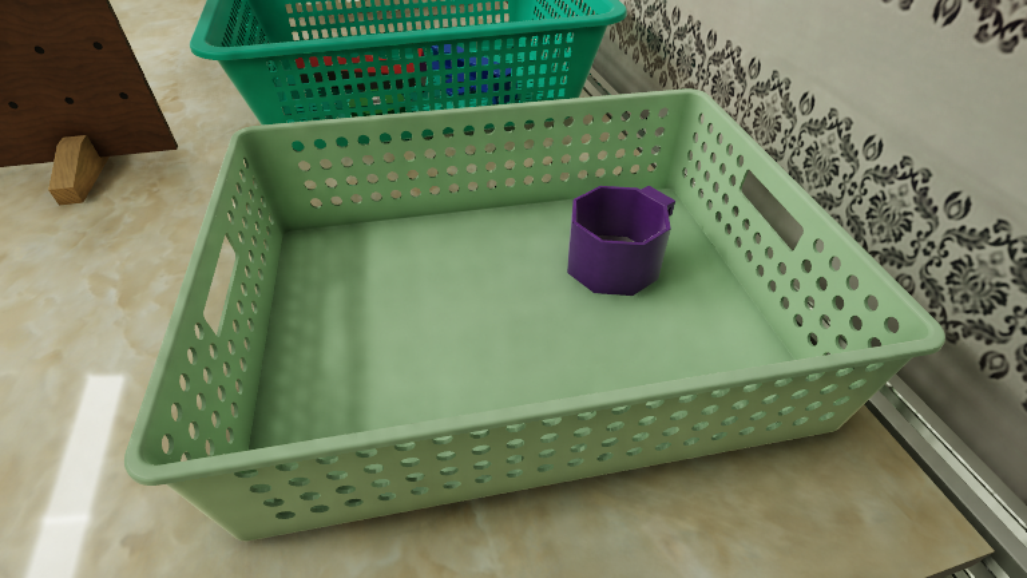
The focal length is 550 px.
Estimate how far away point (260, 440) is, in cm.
29.0
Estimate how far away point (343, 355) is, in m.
0.331
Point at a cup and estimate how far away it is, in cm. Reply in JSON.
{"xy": [634, 221], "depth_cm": 39.4}
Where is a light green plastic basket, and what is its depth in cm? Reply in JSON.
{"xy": [548, 381], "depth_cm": 31.8}
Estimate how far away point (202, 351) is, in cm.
25.7
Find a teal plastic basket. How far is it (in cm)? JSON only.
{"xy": [269, 87], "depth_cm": 44.0}
